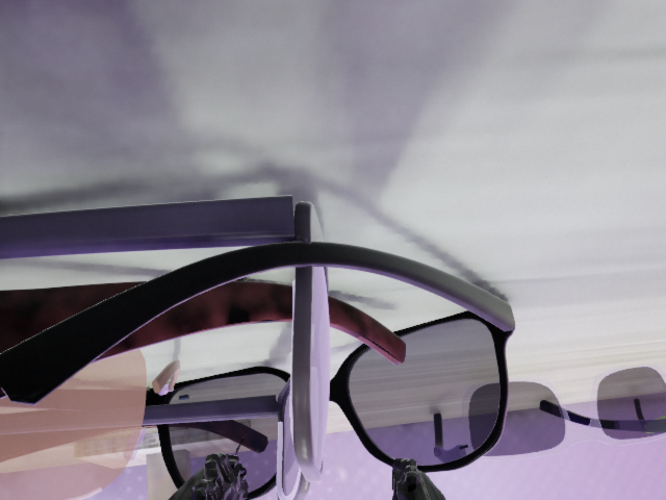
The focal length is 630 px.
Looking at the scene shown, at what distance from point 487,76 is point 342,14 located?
2.4 cm

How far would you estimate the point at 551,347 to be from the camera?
0.890 ft

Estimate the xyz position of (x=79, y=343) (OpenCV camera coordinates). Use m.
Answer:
(-0.028, 0.010, 0.068)

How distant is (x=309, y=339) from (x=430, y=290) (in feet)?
0.15

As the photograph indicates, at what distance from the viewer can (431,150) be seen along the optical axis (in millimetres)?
97

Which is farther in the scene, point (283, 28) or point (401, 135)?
point (401, 135)

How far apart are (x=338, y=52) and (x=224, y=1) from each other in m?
0.01

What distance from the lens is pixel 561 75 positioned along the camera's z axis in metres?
0.08

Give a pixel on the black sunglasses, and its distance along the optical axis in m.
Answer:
(437, 380), 0.198 m

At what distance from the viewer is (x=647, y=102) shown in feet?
0.30

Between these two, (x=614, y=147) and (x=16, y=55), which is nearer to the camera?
(x=16, y=55)

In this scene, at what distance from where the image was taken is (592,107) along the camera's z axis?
0.301 feet

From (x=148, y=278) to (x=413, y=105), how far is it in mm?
72

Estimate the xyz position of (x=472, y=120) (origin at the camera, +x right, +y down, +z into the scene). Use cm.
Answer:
(2.0, -1.9, 9.1)

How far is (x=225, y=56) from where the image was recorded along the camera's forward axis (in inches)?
2.79

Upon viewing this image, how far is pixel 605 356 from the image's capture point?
1.040 feet

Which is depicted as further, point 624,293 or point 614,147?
point 624,293

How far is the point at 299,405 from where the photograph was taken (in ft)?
0.29
